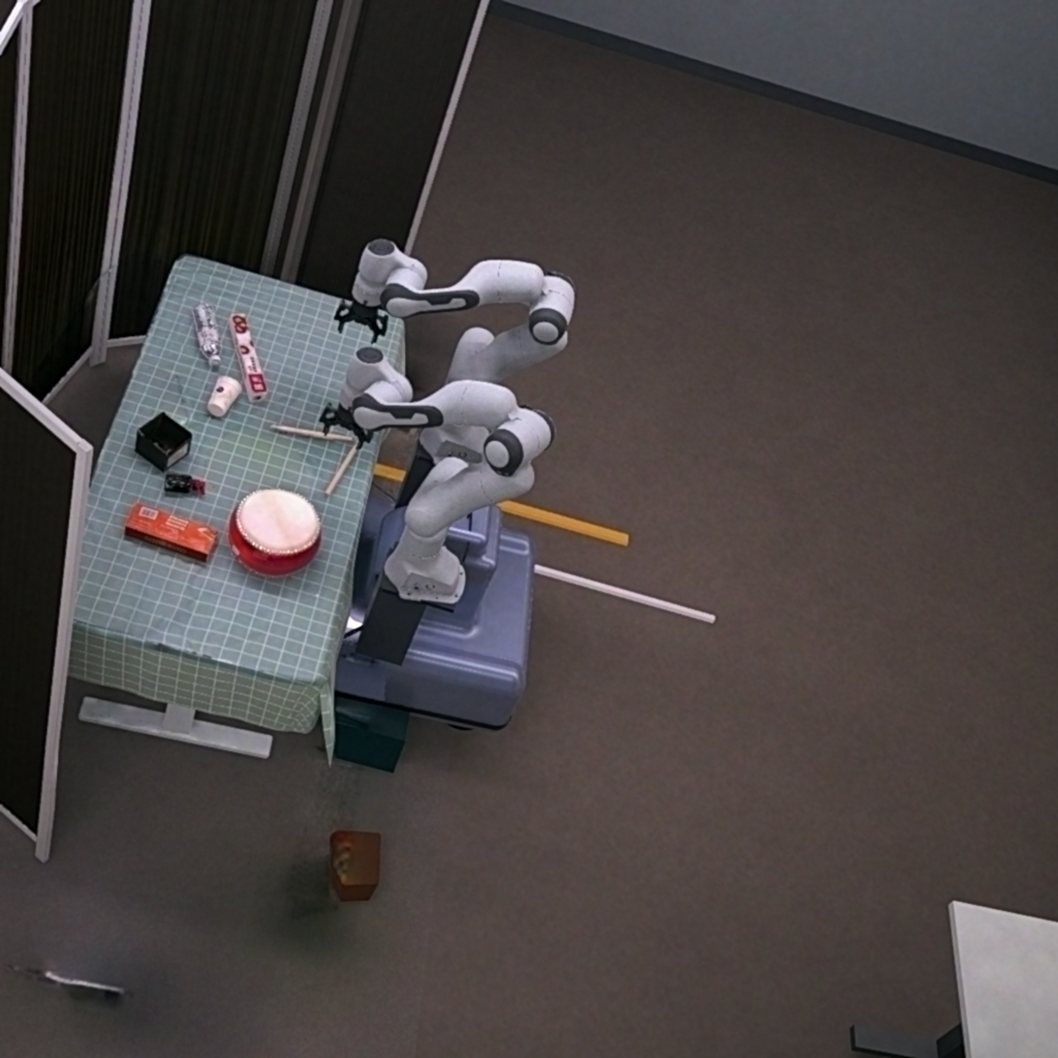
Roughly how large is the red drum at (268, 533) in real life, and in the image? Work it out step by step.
True size ≈ 24.1 cm
Opposite edges: (228, 533), (321, 533)
Size in the image = 321 − 228 = 93 px
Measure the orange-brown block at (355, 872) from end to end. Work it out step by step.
True size ≈ 19.6 cm
Opposite edges: (355, 830), (355, 900)
Size in the image = 900 − 830 = 70 px
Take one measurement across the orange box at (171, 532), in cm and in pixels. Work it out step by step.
True size ≈ 22.9 cm
Opposite edges: (128, 518), (212, 546)
Size in the image = √((212 − 128)² + (546 − 518)²) = 89 px
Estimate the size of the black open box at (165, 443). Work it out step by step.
True size ≈ 14.5 cm
Opposite edges: (141, 425), (183, 457)
Size in the image = √((183 − 141)² + (457 − 425)²) = 53 px
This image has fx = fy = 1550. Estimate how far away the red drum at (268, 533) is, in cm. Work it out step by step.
Depth = focal length × true size / size in the image = 1550 × 24.1 / 93 = 401.7 cm
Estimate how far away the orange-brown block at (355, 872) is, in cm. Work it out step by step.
Depth = focal length × true size / size in the image = 1550 × 19.6 / 70 = 434.0 cm
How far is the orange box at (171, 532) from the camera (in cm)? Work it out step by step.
Depth = focal length × true size / size in the image = 1550 × 22.9 / 89 = 398.8 cm
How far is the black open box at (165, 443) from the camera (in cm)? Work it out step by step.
Depth = focal length × true size / size in the image = 1550 × 14.5 / 53 = 424.1 cm
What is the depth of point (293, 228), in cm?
522.2
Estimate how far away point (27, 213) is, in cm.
424.5
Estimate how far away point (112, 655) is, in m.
3.941
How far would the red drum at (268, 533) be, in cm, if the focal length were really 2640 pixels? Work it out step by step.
Depth = focal length × true size / size in the image = 2640 × 24.1 / 93 = 684.1 cm
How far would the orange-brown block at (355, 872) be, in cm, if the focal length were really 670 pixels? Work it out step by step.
Depth = focal length × true size / size in the image = 670 × 19.6 / 70 = 187.6 cm
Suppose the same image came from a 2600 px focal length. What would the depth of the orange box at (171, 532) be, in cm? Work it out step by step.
Depth = focal length × true size / size in the image = 2600 × 22.9 / 89 = 669.0 cm
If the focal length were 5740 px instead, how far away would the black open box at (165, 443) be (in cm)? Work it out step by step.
Depth = focal length × true size / size in the image = 5740 × 14.5 / 53 = 1570.4 cm
